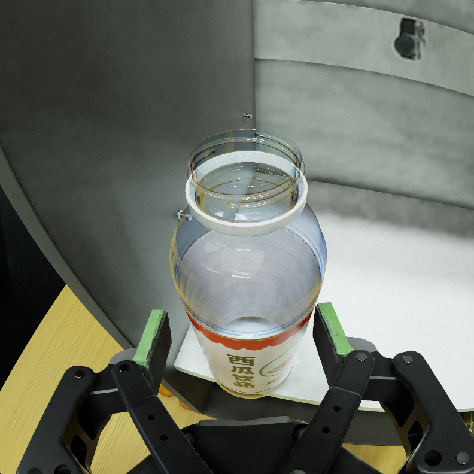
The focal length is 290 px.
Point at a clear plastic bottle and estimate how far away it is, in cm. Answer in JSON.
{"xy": [256, 285], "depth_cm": 8.9}
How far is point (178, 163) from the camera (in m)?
0.182
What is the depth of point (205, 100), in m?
0.204
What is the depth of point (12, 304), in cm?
83.3
